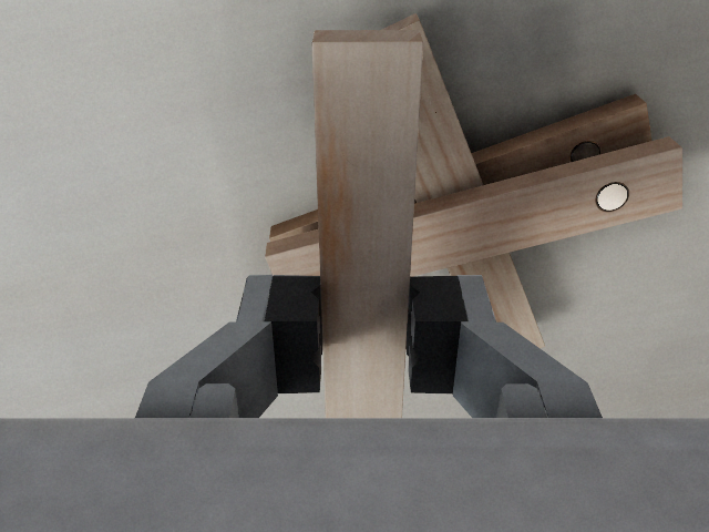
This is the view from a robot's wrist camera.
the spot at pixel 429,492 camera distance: 75 mm.
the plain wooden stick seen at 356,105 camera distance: 108 mm.
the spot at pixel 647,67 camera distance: 169 mm.
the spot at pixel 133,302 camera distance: 204 mm.
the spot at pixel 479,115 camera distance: 175 mm.
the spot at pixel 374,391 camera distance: 144 mm.
